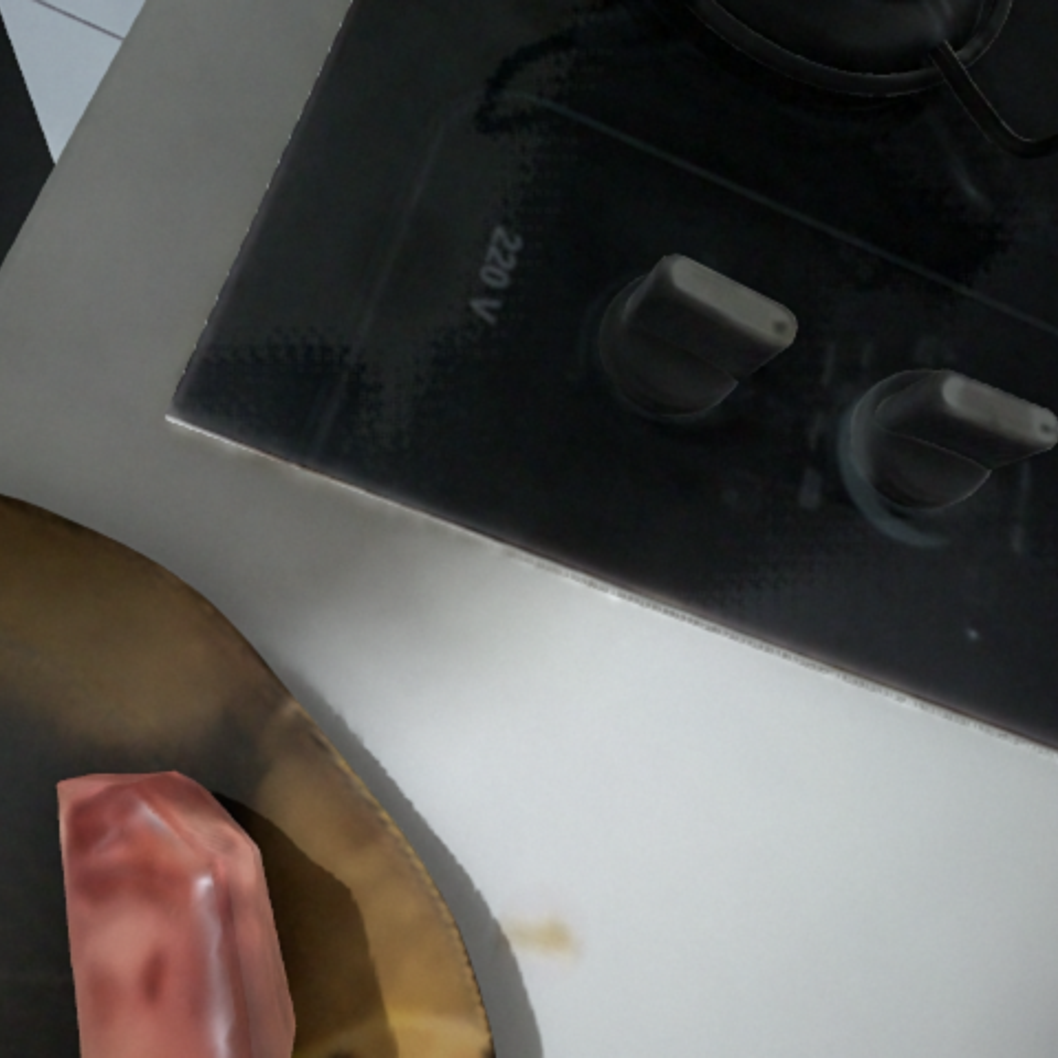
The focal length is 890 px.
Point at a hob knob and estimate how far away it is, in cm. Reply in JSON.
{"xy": [926, 419], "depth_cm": 21.6}
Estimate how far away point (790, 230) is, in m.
0.252
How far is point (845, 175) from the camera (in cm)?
26.2
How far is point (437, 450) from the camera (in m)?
0.213
